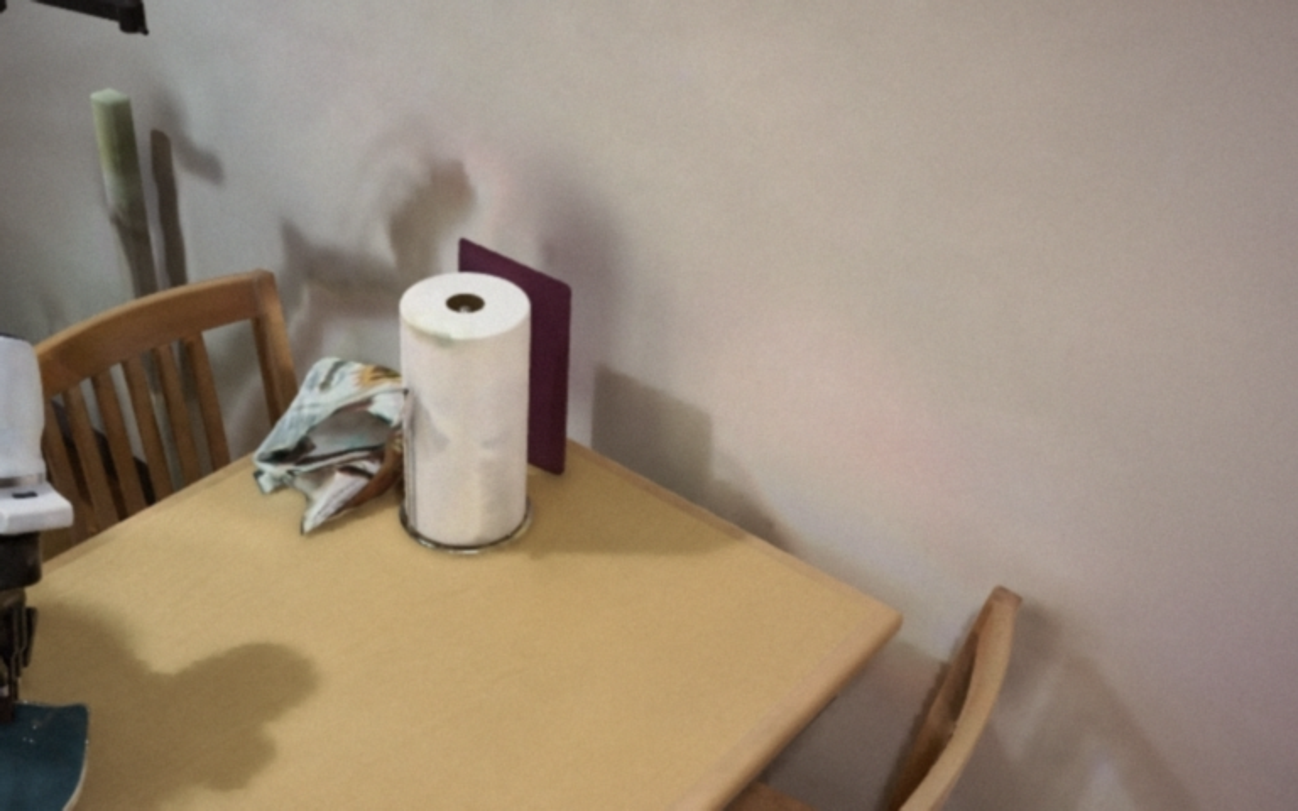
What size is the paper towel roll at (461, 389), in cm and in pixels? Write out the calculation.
Physical size ~ 31.2 cm
Edges: (458, 545), (465, 272)
Apparent size = sqrt((465 - 458)**2 + (545 - 272)**2) = 273 px
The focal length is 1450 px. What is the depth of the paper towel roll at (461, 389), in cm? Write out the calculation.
Depth = focal length * physical size / apparent size = 1450 * 31.2 / 273 = 165.7 cm
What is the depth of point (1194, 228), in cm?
129.7
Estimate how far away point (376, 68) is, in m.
1.928
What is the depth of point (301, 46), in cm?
201.1
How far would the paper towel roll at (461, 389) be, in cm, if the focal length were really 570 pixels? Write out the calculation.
Depth = focal length * physical size / apparent size = 570 * 31.2 / 273 = 65.1 cm
